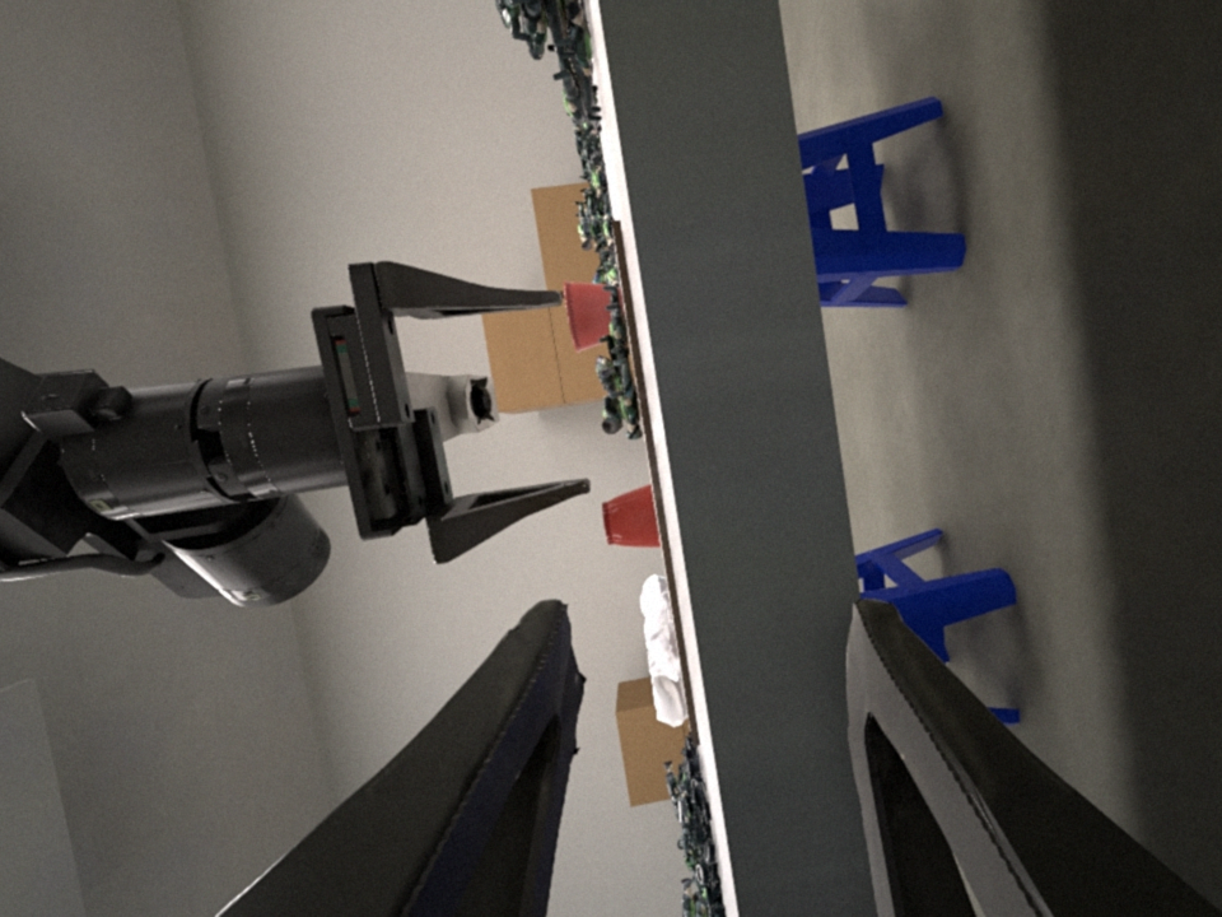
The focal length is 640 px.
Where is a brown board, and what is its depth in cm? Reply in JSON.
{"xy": [647, 414], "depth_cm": 19.2}
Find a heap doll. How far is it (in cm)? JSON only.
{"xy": [578, 46], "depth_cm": 18.7}
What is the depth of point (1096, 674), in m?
1.137
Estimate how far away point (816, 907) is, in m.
0.115
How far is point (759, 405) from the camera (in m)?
0.110
